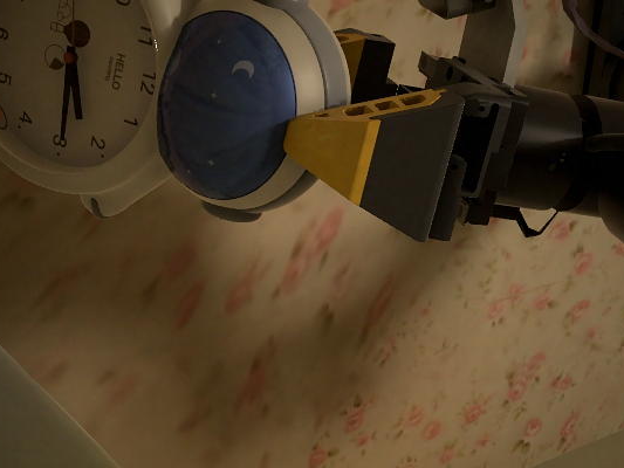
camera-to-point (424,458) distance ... 963 mm
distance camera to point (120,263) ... 733 mm
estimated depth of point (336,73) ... 508 mm
